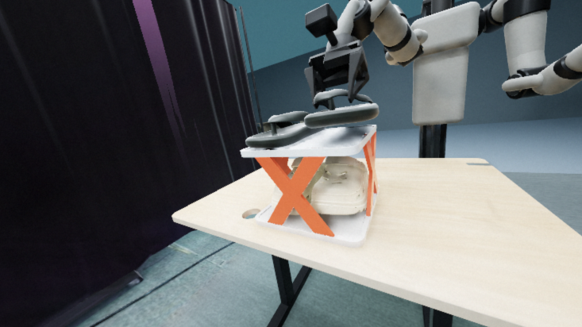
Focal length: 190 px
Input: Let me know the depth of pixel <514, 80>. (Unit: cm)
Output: About 55.7 centimetres
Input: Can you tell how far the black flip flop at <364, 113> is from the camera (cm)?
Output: About 26.9 centimetres
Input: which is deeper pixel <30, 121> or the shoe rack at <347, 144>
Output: Pixel <30, 121>
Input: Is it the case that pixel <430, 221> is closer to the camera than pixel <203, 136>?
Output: Yes
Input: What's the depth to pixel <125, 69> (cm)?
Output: About 117.3 centimetres
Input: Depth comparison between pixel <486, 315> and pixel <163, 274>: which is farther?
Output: Pixel <163, 274>
